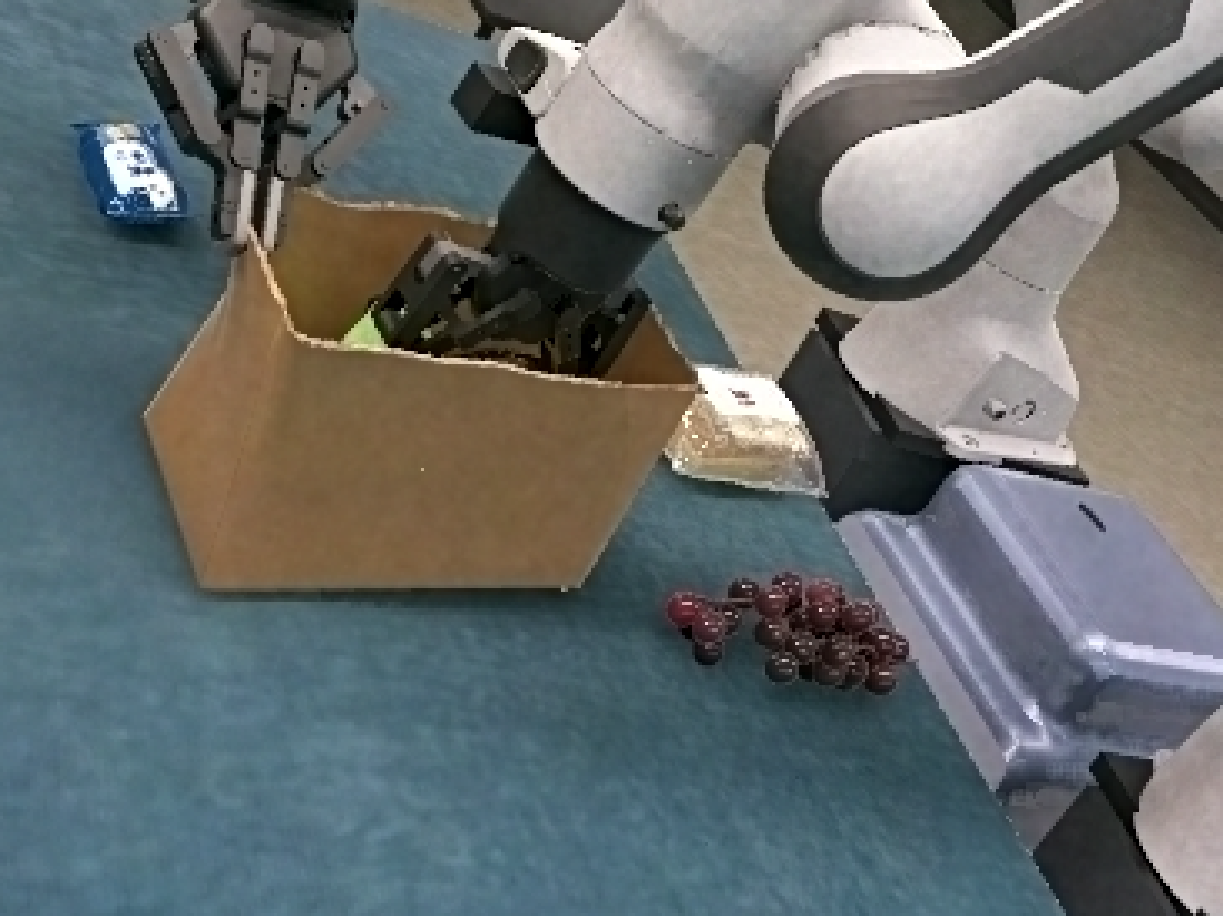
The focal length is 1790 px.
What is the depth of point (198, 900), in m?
0.705
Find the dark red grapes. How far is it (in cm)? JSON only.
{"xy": [843, 633], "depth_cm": 103.9}
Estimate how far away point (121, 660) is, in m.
0.791
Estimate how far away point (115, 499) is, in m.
0.878
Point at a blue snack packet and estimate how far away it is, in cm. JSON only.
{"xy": [118, 155], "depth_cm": 109.8}
